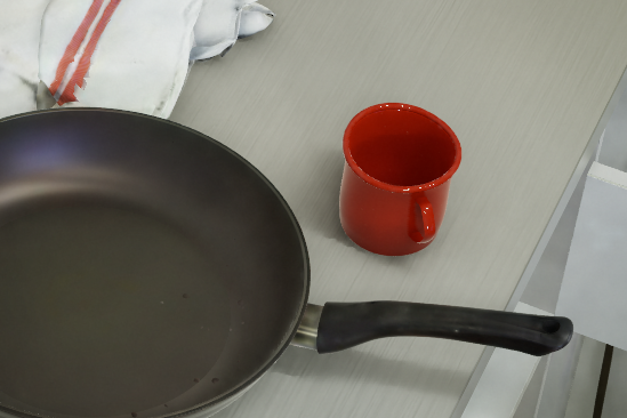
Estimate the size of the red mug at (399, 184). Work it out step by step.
Actual size ~ 11.5 cm
Endpoints: (396, 255), (404, 104)
Size in the image = sqrt((404 - 396)**2 + (255 - 104)**2) = 151 px
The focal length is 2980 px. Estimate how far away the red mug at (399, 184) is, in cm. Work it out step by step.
Depth = focal length * actual size / size in the image = 2980 * 11.5 / 151 = 227.0 cm
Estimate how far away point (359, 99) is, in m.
2.365
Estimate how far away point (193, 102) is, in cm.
234.2
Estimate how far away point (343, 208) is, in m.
2.246
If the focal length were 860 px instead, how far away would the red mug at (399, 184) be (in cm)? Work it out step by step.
Depth = focal length * actual size / size in the image = 860 * 11.5 / 151 = 65.5 cm
